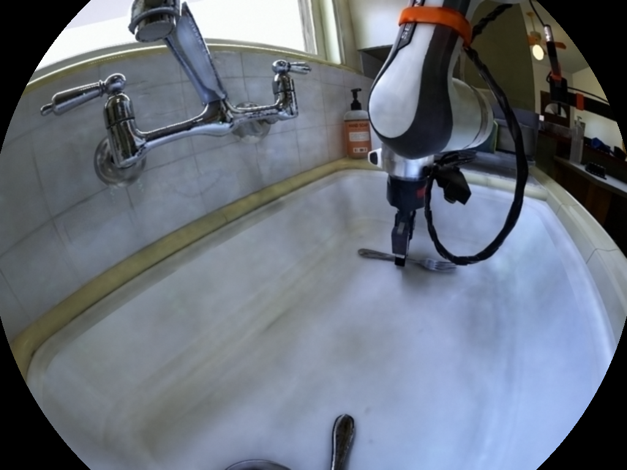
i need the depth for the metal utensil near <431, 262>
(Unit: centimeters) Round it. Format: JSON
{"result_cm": 40}
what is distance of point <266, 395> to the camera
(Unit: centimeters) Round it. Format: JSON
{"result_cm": 23}
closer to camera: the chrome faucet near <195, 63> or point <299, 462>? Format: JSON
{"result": "chrome faucet near <195, 63>"}
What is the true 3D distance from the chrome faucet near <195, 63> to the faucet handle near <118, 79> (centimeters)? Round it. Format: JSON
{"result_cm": 7}
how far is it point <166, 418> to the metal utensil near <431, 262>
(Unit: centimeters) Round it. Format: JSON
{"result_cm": 52}
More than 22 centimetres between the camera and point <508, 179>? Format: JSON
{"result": true}
